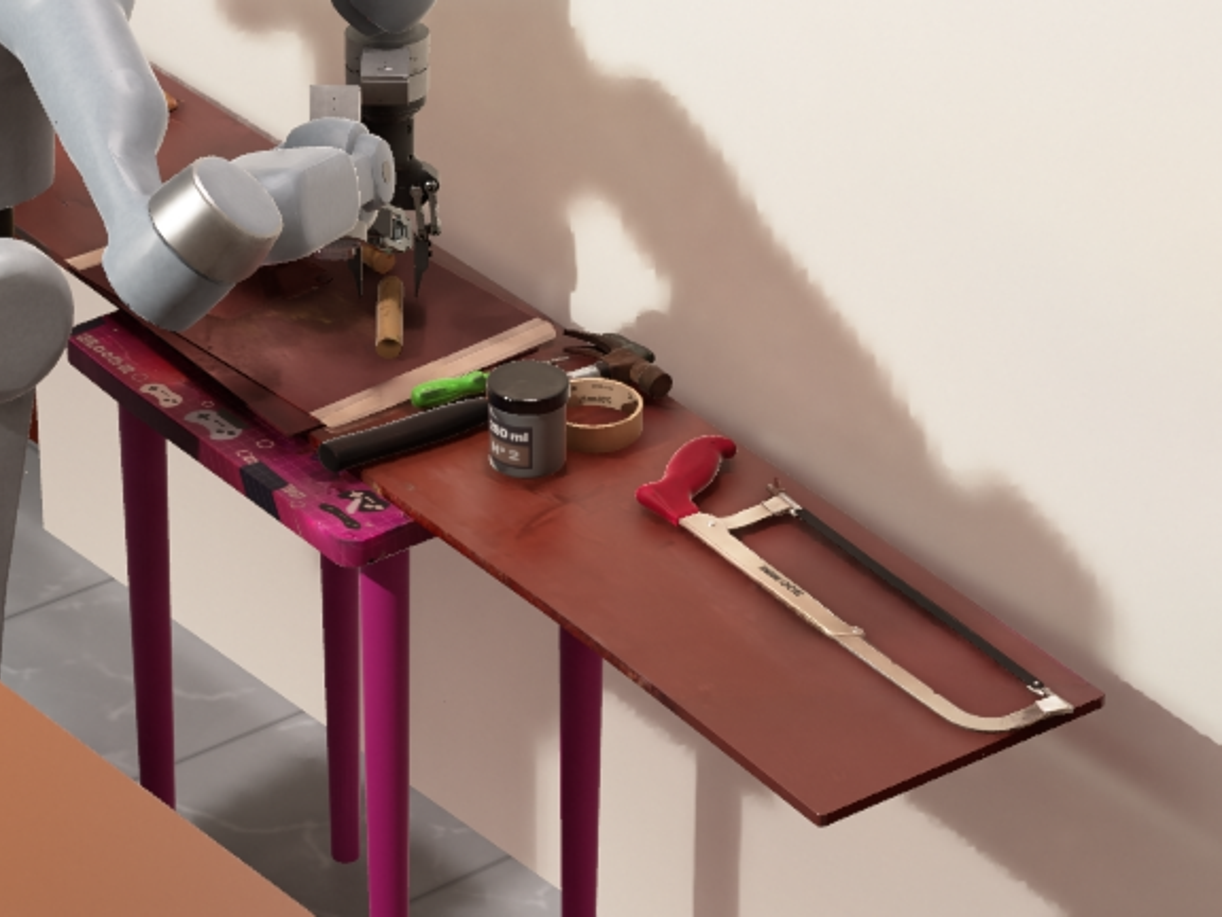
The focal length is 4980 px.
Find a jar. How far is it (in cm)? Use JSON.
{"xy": [537, 436], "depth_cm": 425.8}
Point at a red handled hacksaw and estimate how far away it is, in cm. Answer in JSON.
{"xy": [677, 508], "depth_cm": 420.7}
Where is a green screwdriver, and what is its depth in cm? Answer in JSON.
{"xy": [423, 395], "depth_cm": 437.6}
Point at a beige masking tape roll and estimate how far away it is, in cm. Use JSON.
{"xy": [624, 434], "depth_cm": 432.1}
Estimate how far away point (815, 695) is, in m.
4.001
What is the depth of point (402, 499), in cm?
425.7
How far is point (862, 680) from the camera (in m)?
4.020
